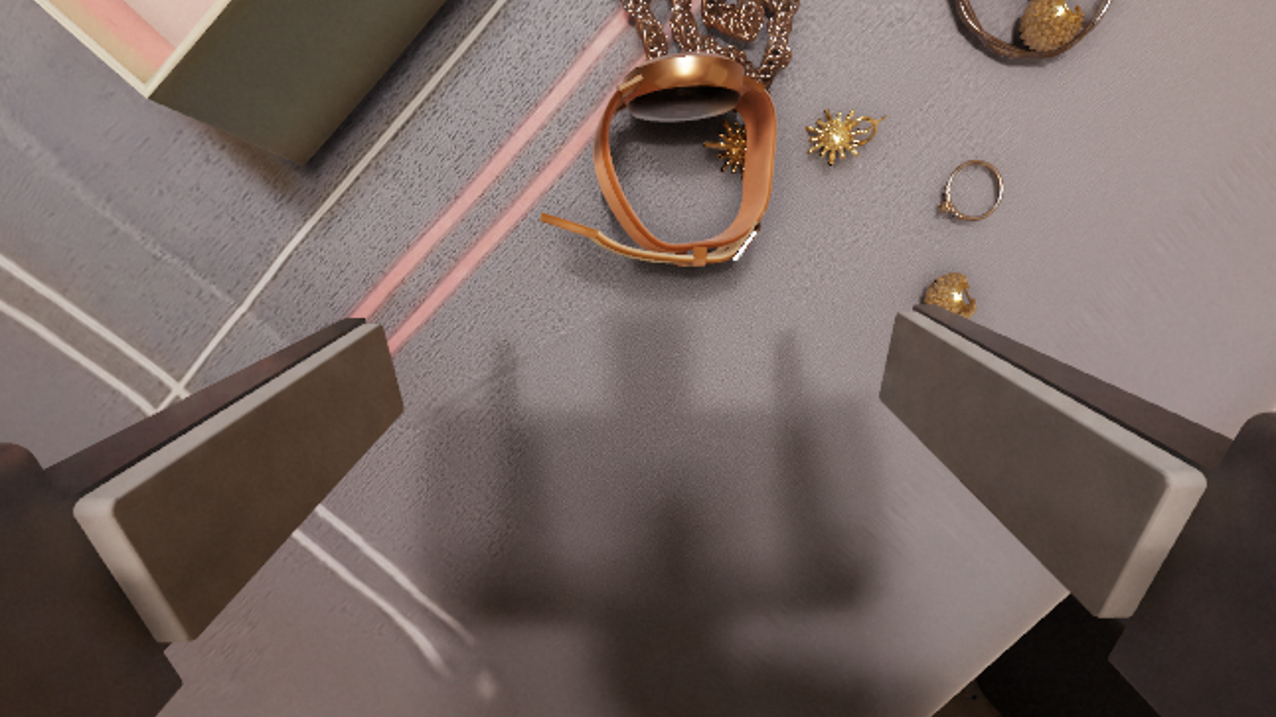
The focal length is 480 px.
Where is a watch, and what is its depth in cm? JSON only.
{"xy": [668, 78], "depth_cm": 12.8}
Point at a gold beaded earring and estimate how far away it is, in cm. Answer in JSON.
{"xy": [1053, 30], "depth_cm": 15.1}
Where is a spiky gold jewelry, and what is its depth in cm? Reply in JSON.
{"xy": [838, 137], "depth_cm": 15.9}
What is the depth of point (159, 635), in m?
0.046
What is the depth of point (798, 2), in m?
0.155
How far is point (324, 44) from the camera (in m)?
0.133
